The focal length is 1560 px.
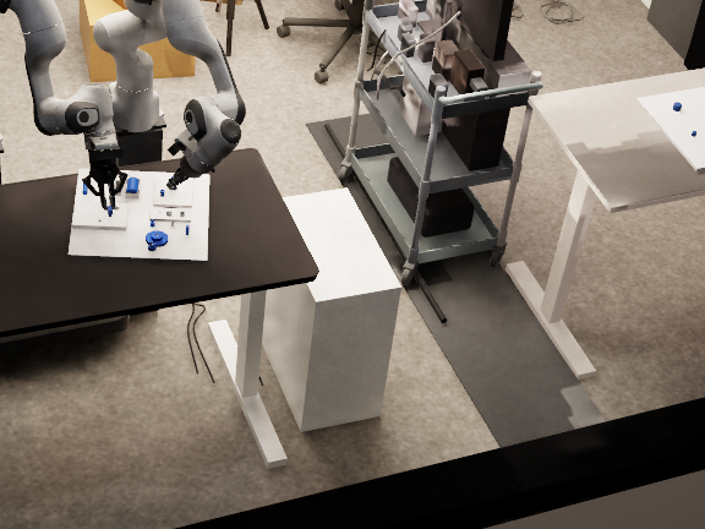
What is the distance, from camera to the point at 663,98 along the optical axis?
5.135 metres

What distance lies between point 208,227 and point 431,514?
3.660 feet

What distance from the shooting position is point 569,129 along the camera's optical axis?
496.5cm

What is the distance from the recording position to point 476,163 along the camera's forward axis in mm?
5396

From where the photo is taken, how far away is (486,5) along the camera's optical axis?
505.6 centimetres

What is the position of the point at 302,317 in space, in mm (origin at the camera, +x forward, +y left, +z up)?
(4737, 150, -162)

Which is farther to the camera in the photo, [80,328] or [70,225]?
[80,328]

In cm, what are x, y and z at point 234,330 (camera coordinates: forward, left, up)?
(527.9, 39.9, -22.1)

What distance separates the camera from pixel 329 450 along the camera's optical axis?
492.1 centimetres

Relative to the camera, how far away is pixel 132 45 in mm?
4569

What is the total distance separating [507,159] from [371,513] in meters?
1.419

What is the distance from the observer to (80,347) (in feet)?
16.887

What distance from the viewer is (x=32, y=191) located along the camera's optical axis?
4.521m

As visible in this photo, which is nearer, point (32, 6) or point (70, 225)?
point (32, 6)

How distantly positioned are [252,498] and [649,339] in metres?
1.580

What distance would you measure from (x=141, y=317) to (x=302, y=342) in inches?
29.67

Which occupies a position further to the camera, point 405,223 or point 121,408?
point 405,223

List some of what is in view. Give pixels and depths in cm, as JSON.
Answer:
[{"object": "table", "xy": [624, 168], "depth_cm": 485.0}, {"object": "dark grey runner", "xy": [517, 403], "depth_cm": 514.6}, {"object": "board", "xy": [703, 127], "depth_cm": 503.3}, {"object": "cart", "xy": [440, 181], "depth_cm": 529.4}]
